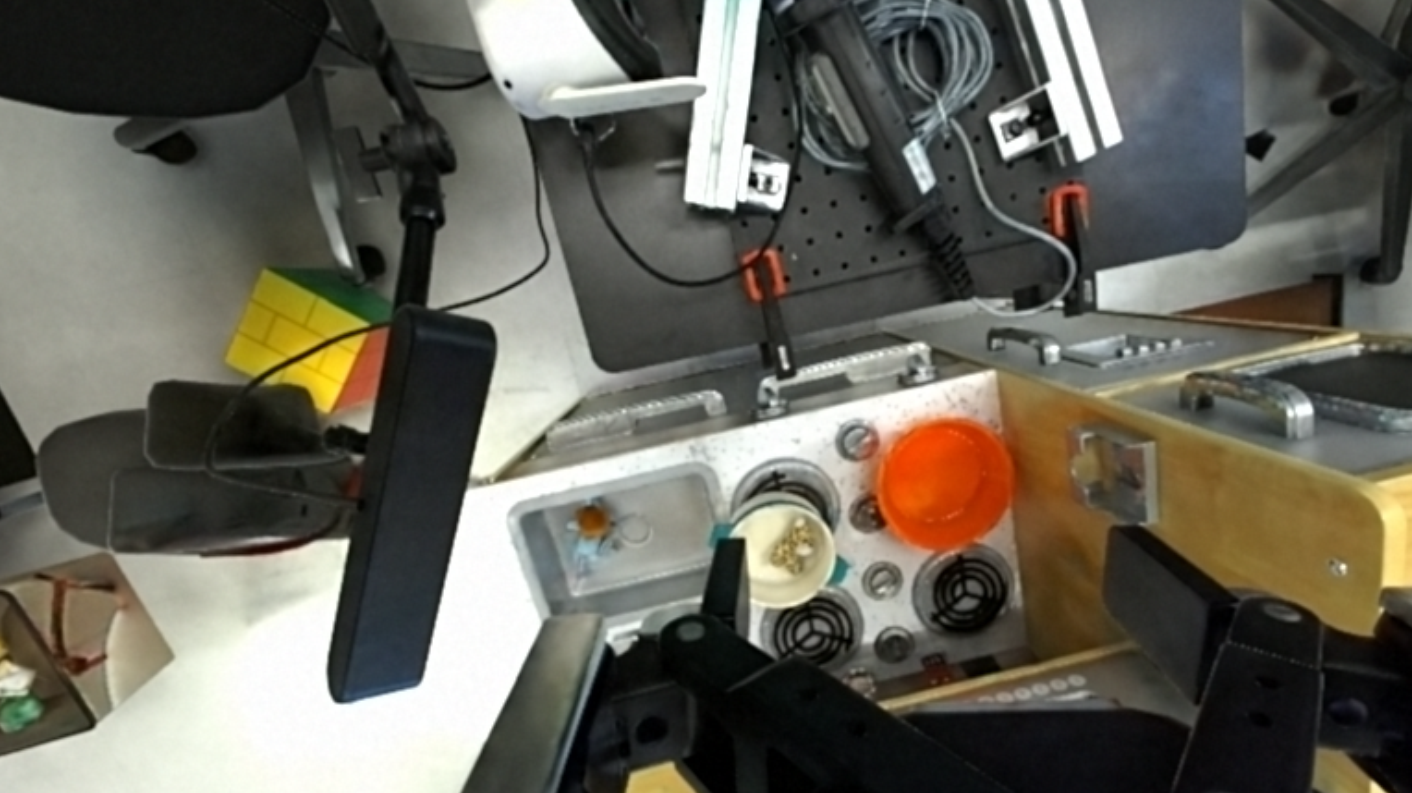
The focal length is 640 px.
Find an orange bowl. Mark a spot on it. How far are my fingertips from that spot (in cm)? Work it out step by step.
Where the fingertips would meet: at (920, 541), depth ≈ 16.7 cm
Orange bowl: at (943, 496), depth ≈ 77.3 cm
Forward = object depth - fingertip depth = 77.3 - 16.7 = 60.6 cm
Right of the fingertips ≈ 16.6 cm
Down from the fingertips ≈ 3.9 cm
Distance = √(forward² + right² + down²) = √(60.6² + 16.6² + 3.9²) = 63.0 cm
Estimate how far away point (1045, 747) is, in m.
0.083
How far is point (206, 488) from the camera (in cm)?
104.1
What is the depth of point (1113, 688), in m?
0.546
